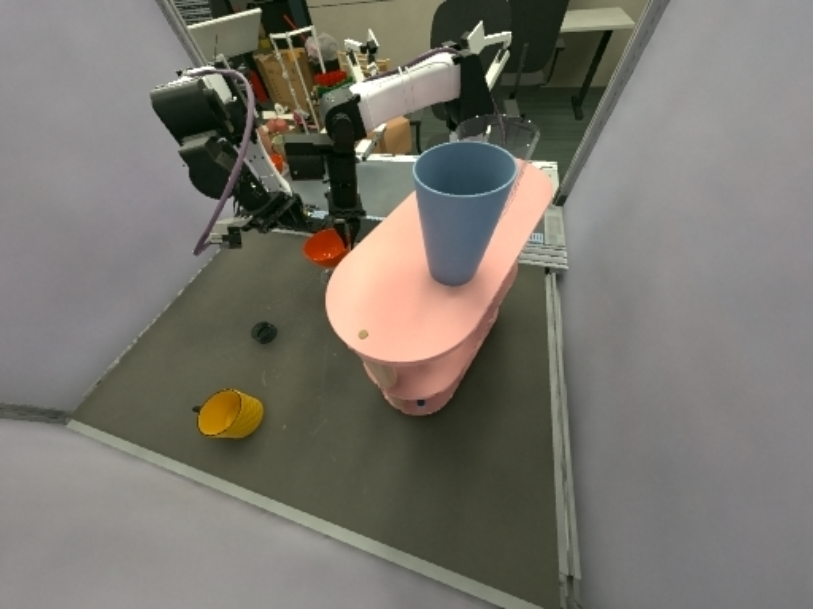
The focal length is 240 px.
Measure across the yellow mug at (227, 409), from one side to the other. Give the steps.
Actual span ≈ 9.6 cm
Opposite edges: (227, 388), (227, 437)
Span in pixels = 437 - 388 = 49 px
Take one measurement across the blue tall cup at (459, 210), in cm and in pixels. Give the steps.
Actual span ≈ 7.2 cm
Opposite edges: (416, 193), (496, 226)
Span in pixels = √((496 - 416)² + (226 - 193)²) = 87 px
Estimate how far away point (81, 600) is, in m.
0.20
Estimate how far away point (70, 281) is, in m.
0.61
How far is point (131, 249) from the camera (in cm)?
71.4
